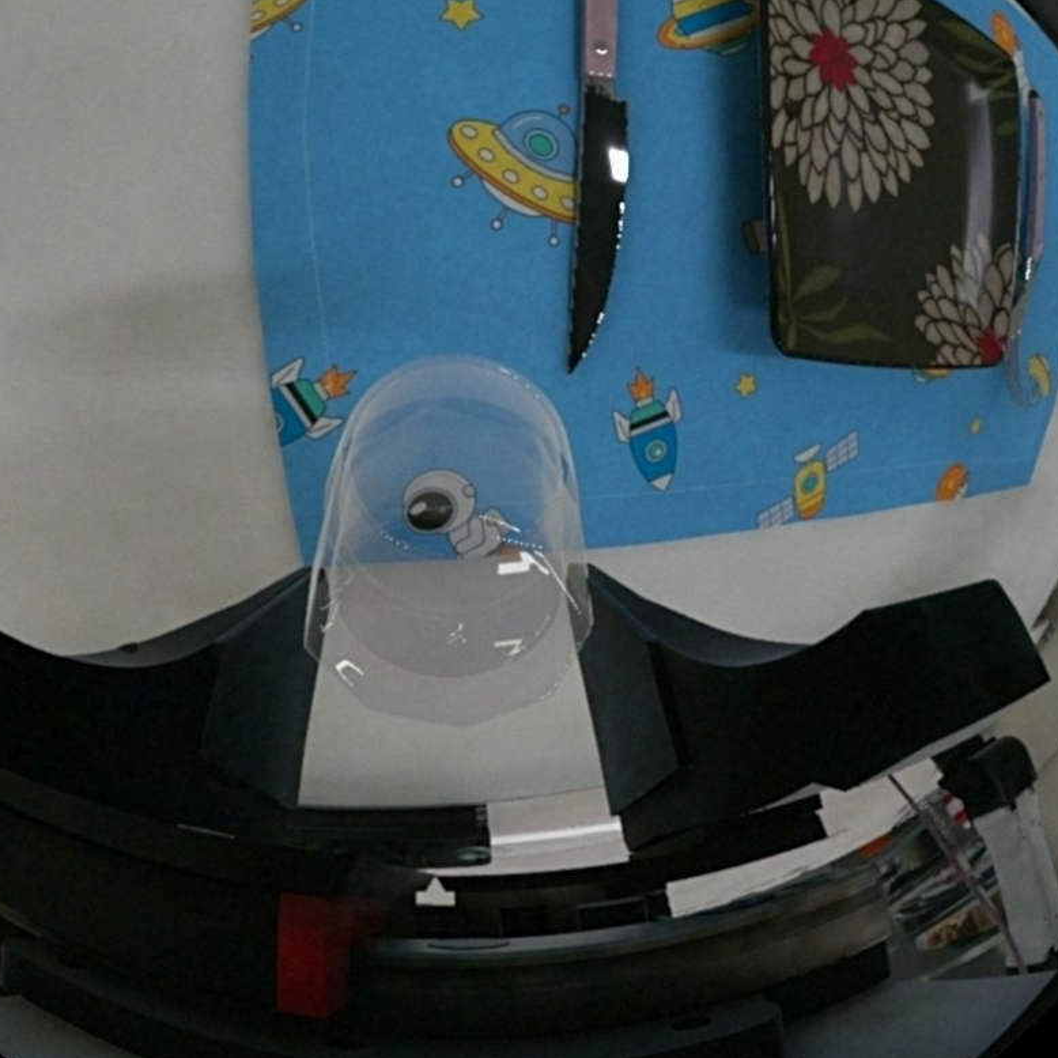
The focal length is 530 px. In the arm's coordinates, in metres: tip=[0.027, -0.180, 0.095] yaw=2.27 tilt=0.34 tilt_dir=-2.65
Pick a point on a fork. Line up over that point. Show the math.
Fork: at (1035, 196)
Where the gripper would land: (439, 433)
Error right in the image ≈ 0.372 m
Error up in the image ≈ 0.152 m
Image right, in the arm's axes = (cos(yaw), sin(yaw)) = (cos(2.27), sin(2.27)) = (-0.644, 0.765)
Image up, in the arm's axes = (-sin(yaw), cos(yaw)) = (-0.765, -0.644)
Move = error right × image right + error up × image up = 0.372 × (-0.644, 0.765) + 0.152 × (-0.765, -0.644) = (-0.356, 0.187) m
Goal = tip + move = (0.027, -0.180) + (-0.356, 0.187) = (-0.329, 0.007) m
Distance to move = √((-0.356)² + 0.187²) = 0.402 m
Lined up to begin with (within 0.02 m)? 0.402 ≥ 0.02, so no
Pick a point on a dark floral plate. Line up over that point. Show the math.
Dark floral plate: at (858, 192)
Where the gripper would land: (439, 433)
Error right in the image ≈ 0.190 m
Error up in the image ≈ 0.113 m
Image right, in the arm's axes = (cos(yaw), sin(yaw)) = (cos(2.27), sin(2.27)) = (-0.644, 0.765)
Image up, in the arm's axes = (-sin(yaw), cos(yaw)) = (-0.765, -0.644)
Move = error right × image right + error up × image up = 0.190 × (-0.644, 0.765) + 0.113 × (-0.765, -0.644) = (-0.209, 0.073) m
Goal = tip + move = (0.027, -0.180) + (-0.209, 0.073) = (-0.182, -0.107) m
Distance to move = √((-0.209)² + 0.073²) = 0.221 m
Lined up to begin with (within 0.02 m)? 0.221 ≥ 0.02, so no
